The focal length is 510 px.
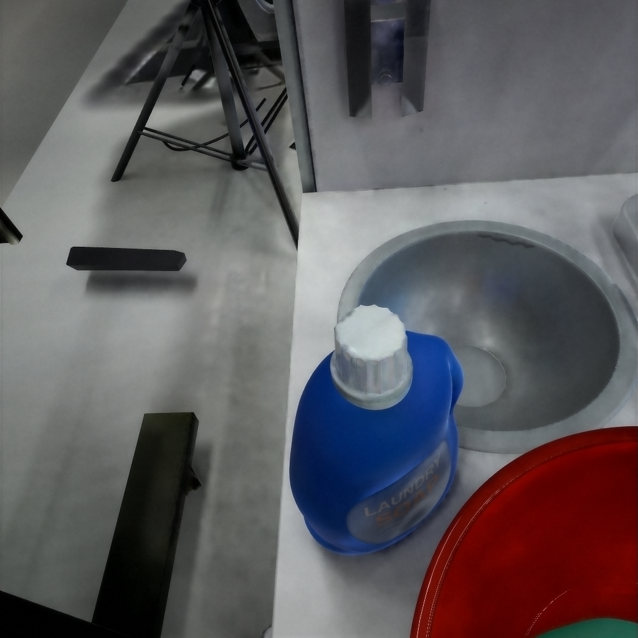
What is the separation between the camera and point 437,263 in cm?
35.4

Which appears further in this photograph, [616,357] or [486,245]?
[486,245]

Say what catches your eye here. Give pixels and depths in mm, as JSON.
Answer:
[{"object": "grey panel", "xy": [280, 18], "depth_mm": 291}, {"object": "blue detergent bottle", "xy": [354, 468], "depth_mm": 157}]

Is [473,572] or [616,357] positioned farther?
[616,357]

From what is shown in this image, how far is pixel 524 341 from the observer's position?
0.345 meters

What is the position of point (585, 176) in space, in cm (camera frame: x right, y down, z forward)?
(18.8, -10.1, 36.3)

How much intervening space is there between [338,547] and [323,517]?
37 mm

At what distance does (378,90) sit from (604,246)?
6.71 inches

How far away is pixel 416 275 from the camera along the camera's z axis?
13.93 inches

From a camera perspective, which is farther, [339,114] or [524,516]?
[339,114]

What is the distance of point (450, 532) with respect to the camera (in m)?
0.151

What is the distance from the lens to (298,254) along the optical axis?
342mm

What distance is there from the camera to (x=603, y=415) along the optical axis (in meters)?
0.250

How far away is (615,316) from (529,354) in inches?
2.55

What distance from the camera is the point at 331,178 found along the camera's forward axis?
37.0 centimetres

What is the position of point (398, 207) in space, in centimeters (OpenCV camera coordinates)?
(5.6, -7.9, 36.1)

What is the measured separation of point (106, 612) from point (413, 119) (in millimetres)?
565

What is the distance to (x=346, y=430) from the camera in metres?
0.153
